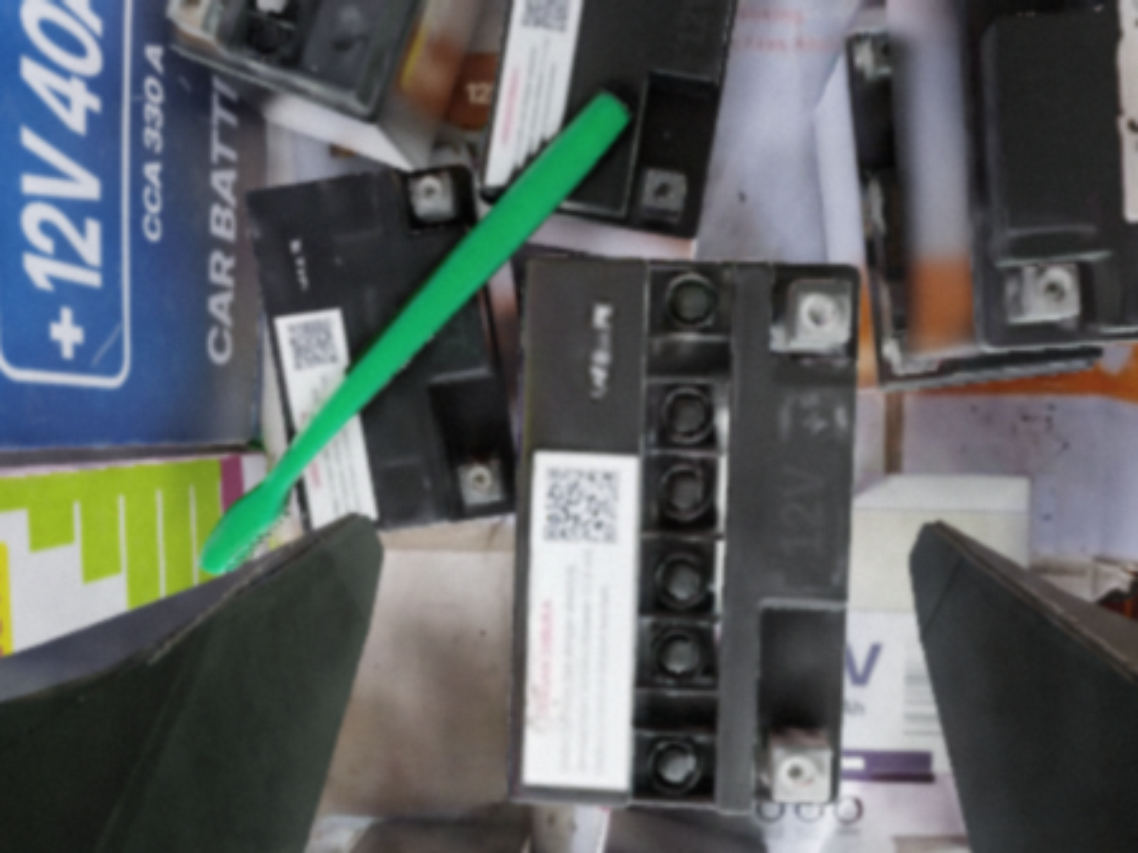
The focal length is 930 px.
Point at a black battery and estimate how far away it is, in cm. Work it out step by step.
Position in the image: (659, 686)
Endpoints: (676, 807), (692, 259)
Apparent size = sqrt((692 - 676)^2 + (807 - 259)^2) = 548 px
Actual size ≈ 11.1 cm
Depth = focal length * actual size / apparent size = 930 * 11.1 / 548 = 18.8 cm
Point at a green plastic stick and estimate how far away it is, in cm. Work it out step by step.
Position in the image: (412, 318)
Endpoints: (204, 571), (616, 99)
Apparent size = sqrt((616 - 204)^2 + (571 - 99)^2) = 627 px
Actual size ≈ 19.1 cm
Depth = focal length * actual size / apparent size = 930 * 19.1 / 627 = 28.3 cm
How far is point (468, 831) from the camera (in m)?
0.381
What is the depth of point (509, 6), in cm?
28.5
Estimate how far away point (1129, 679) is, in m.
0.084
